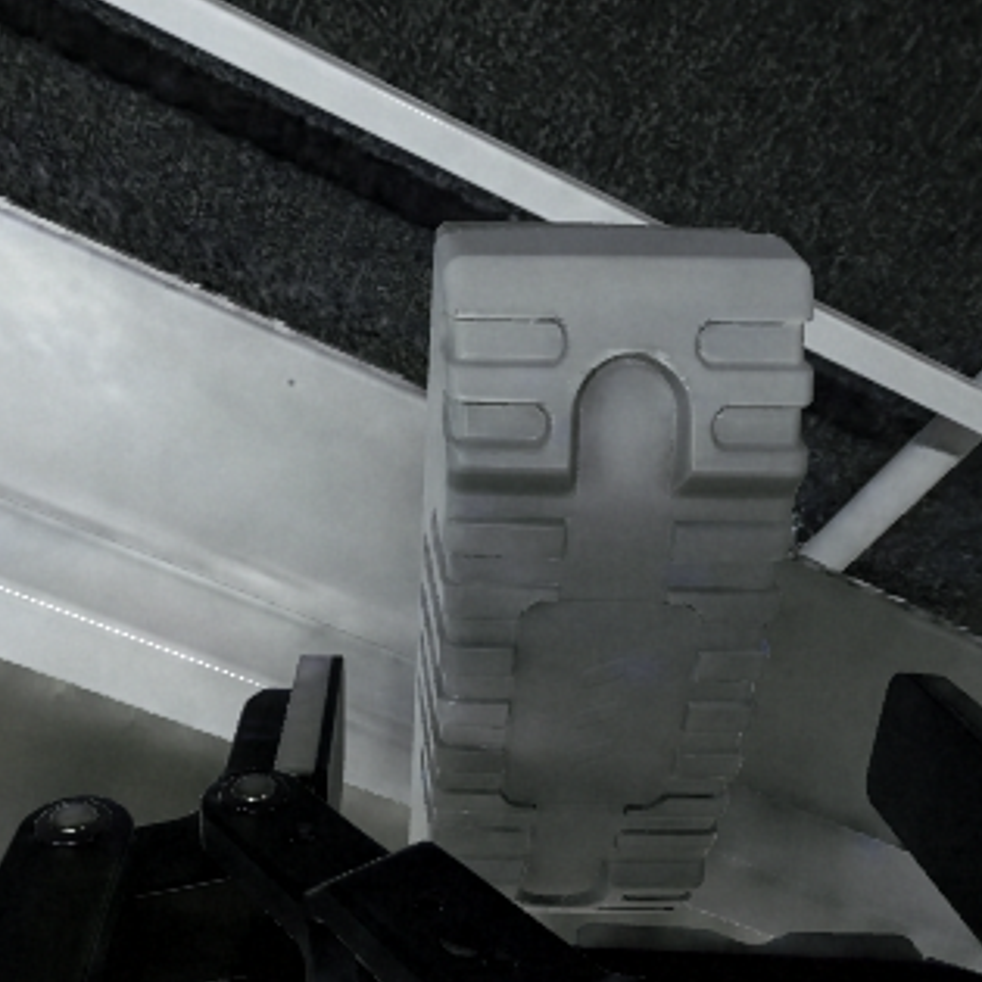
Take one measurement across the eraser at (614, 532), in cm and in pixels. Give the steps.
Physical span ≈ 12.5 cm
Edges: (598, 913), (627, 224)
Span in pixels = √((627 - 598)² + (913 - 224)²) = 690 px
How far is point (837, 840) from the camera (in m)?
0.278
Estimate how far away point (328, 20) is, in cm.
74.9
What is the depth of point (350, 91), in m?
0.584
